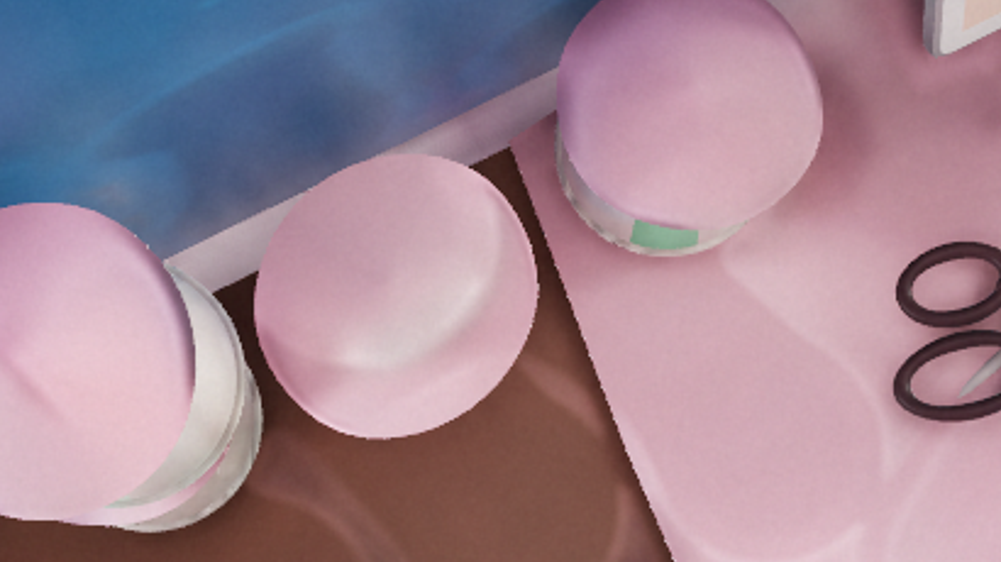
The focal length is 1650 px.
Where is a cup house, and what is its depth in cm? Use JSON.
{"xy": [667, 81], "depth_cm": 45.7}
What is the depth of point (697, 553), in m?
0.528
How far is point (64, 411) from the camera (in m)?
0.382
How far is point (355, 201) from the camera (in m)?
0.465
